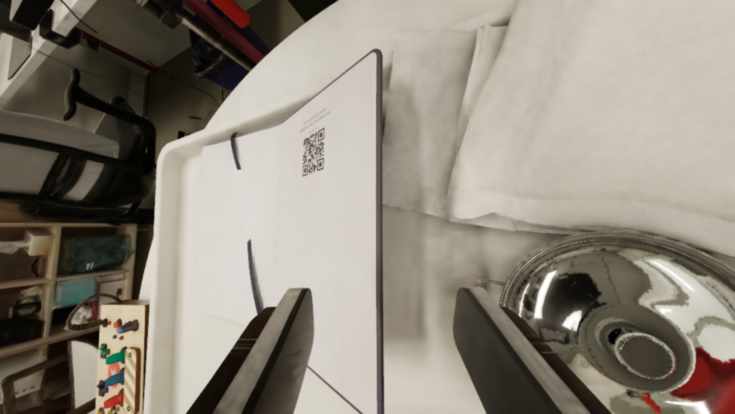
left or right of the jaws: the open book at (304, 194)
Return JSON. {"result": "left"}
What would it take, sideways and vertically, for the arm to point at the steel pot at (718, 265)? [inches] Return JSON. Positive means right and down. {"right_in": 5.5, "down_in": -0.2}
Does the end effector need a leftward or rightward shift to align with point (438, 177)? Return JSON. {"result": "right"}
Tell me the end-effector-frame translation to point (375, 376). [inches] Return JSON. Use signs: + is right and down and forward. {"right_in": -0.1, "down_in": 2.4, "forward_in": 0.9}
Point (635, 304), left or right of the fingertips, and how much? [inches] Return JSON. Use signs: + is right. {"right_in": 4.4}
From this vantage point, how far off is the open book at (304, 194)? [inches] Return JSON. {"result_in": 7.1}
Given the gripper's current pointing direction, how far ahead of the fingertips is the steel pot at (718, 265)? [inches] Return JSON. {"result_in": 0.7}
